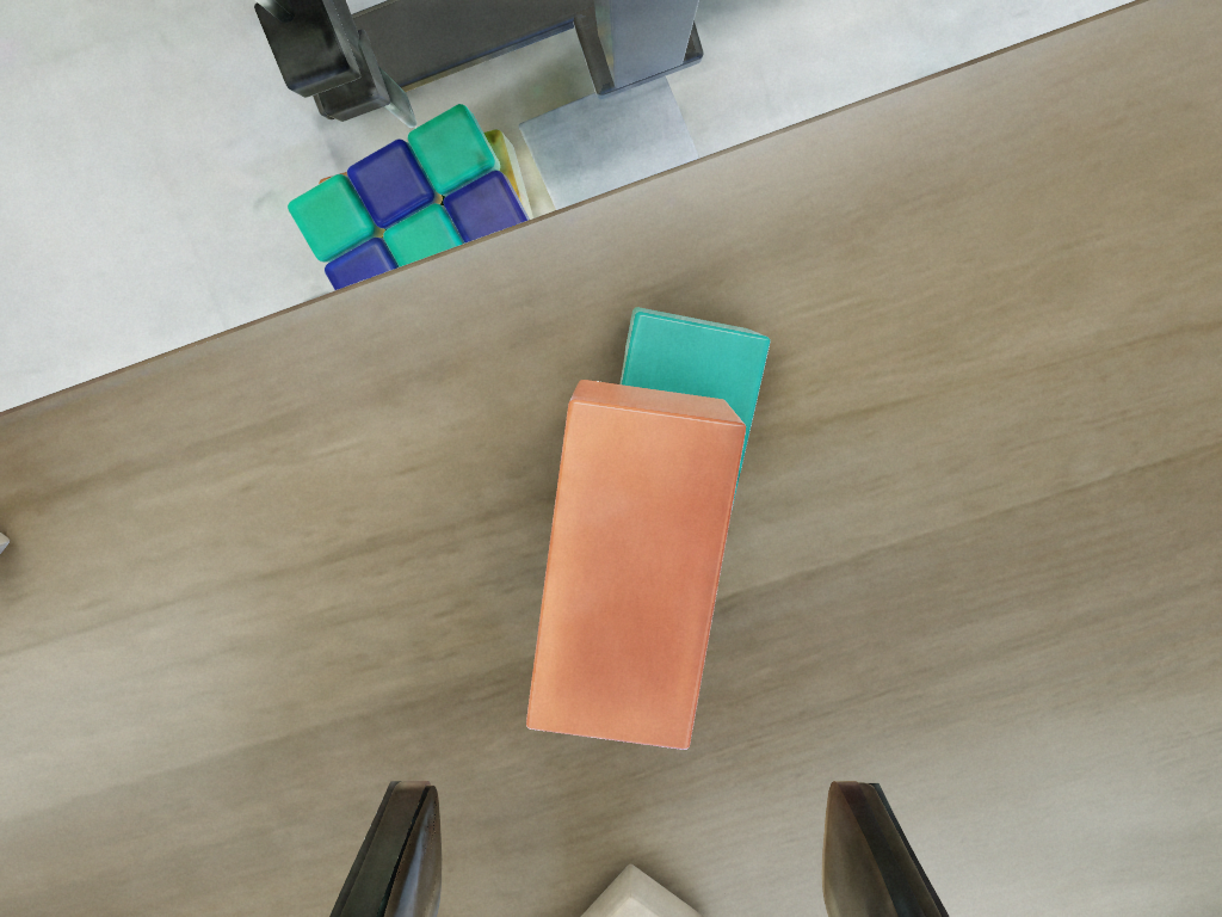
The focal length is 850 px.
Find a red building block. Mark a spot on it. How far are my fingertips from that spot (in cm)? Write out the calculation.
Where the fingertips would meet: pixel (630, 814), depth ≈ 13.7 cm
Red building block: pixel (631, 459), depth ≈ 14.2 cm
Forward = object depth - fingertip depth = 14.2 - 13.7 = 0.5 cm
Right of the fingertips ≈ 0.0 cm
Down from the fingertips ≈ -5.7 cm
Total distance = √(forward² + right² + down²) = √(0.5² + 0.0² + (-5.7)²) = 5.7 cm
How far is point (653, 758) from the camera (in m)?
0.236
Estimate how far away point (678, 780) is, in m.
0.237
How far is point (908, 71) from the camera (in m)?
0.845
